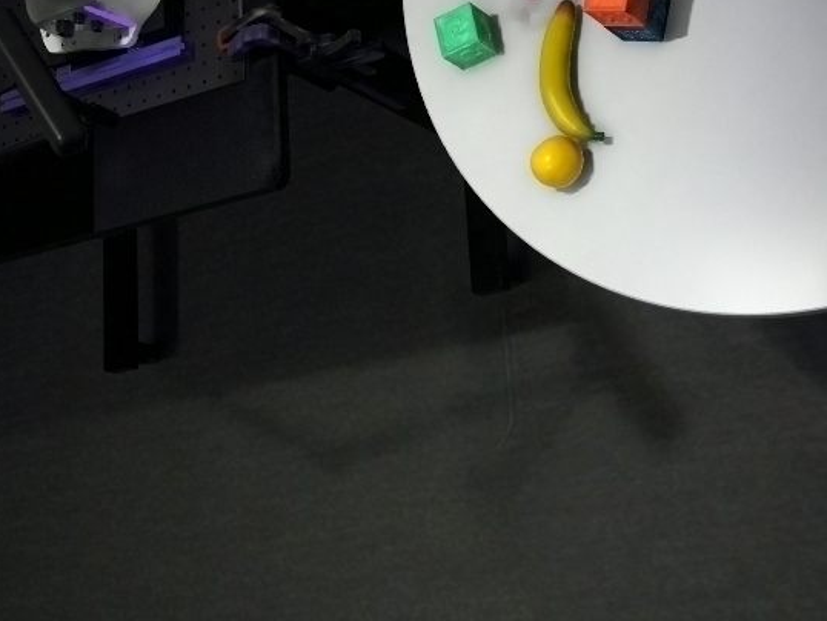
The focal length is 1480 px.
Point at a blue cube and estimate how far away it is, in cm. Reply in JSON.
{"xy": [652, 22], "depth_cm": 168.2}
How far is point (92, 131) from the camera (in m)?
1.99
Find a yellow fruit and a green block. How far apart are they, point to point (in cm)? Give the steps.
Yellow fruit: at (551, 165), depth ≈ 168.2 cm
Green block: at (460, 33), depth ≈ 177.8 cm
Gap in the image plane ≈ 19.8 cm
Depth gap = 177.8 − 168.2 = 9.6 cm
Total distance = √(gap in the image plane² + depth gap²) = √(19.8² + 9.6²) = 22.0 cm
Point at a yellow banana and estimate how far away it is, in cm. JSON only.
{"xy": [561, 112], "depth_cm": 171.5}
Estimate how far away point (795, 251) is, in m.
1.58
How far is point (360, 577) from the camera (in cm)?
261.8
